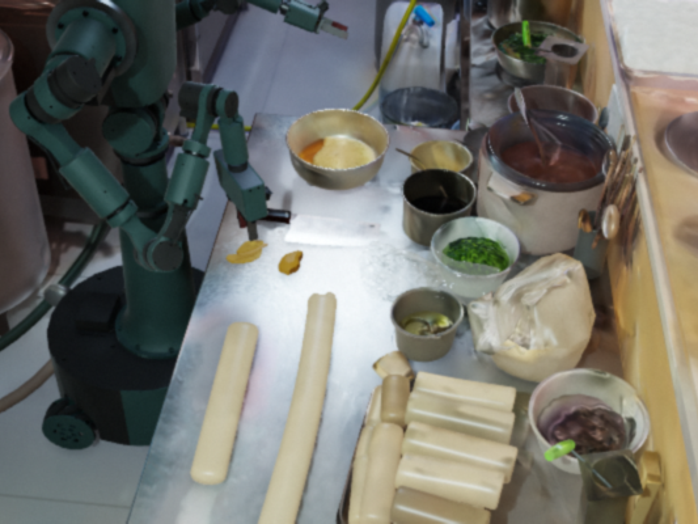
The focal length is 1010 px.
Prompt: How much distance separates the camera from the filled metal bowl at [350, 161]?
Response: ~2.16m

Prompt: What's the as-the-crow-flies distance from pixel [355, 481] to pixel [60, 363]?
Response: ~1.23m

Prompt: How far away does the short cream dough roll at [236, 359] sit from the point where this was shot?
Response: ~1.76m

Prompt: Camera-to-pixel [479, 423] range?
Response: ~1.53m

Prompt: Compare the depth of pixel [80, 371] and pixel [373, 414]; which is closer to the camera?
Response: pixel [373, 414]

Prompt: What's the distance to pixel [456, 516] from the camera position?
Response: ~1.40m

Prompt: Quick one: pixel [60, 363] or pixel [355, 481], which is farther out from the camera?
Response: pixel [60, 363]

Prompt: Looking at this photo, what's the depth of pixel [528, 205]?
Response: ~1.91m

